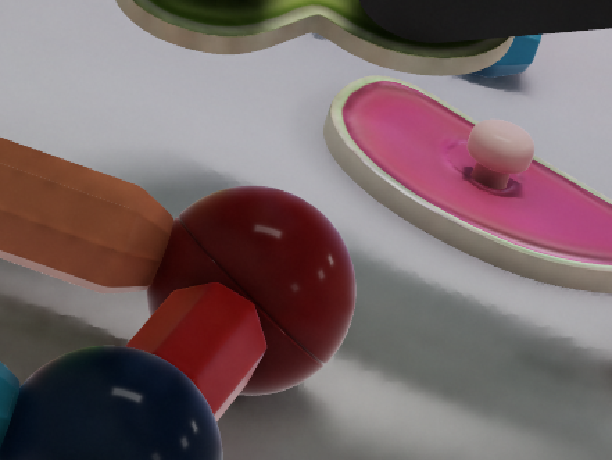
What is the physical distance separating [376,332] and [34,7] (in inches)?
5.02

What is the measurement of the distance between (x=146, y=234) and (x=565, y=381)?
0.10 metres

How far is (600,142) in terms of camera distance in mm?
1074

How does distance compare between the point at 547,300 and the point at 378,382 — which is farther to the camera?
the point at 547,300

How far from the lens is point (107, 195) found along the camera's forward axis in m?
0.89

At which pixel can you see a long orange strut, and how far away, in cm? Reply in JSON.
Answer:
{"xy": [117, 238], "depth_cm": 88.7}

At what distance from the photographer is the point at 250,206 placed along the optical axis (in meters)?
0.89

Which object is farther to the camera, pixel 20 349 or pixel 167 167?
pixel 167 167

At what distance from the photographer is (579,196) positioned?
1029 mm

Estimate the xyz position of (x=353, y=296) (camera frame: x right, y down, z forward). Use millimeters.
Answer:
(8, 11, 896)

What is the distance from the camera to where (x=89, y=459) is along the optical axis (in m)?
0.80

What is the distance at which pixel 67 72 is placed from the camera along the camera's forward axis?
101.3 centimetres

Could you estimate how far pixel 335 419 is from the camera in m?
0.91

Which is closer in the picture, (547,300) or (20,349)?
(20,349)

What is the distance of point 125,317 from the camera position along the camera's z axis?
919 millimetres

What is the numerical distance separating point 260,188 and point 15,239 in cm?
4.2

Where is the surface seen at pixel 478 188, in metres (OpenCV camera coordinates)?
(0.033, -0.008, 1.015)
